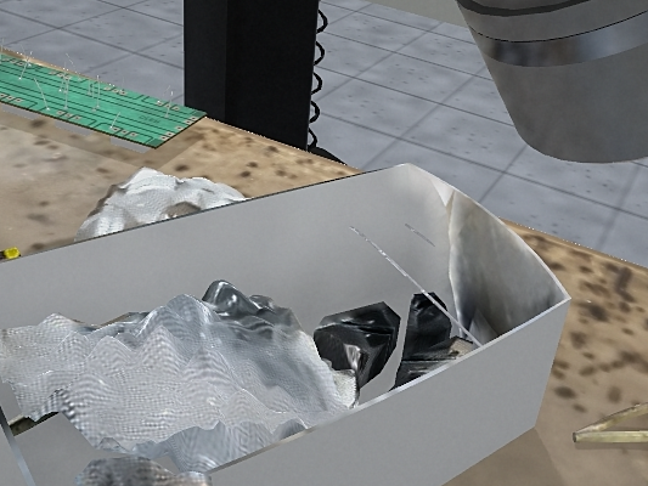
> Is it more than 42 cm from the camera to the thin beige strand at (612, 419)? Write 1 for yes and 0 for no.
0
> What's the depth of the spot at pixel (189, 196) in this frame? No need to be exact.
38 cm.
> Of the spot at pixel (253, 52) and the spot at pixel (471, 214), which has the smaller depth?
The spot at pixel (471, 214).
> From the viewpoint of this shot, is the spot at pixel (219, 37) under 90 cm away? Write 1 for yes and 0 for no.
0
> How far is the spot at pixel (247, 213) from where the picture was taken? No need to be exact.
30 cm.
> When you look at this photo, can you tell me which of the two, the spot at pixel (518, 10) or the spot at pixel (305, 346), is positioned farther away from the camera that took it?
The spot at pixel (305, 346).
> How distant is the thin beige strand at (612, 419) from the spot at pixel (247, 213)? No need to be exact.
15 cm.
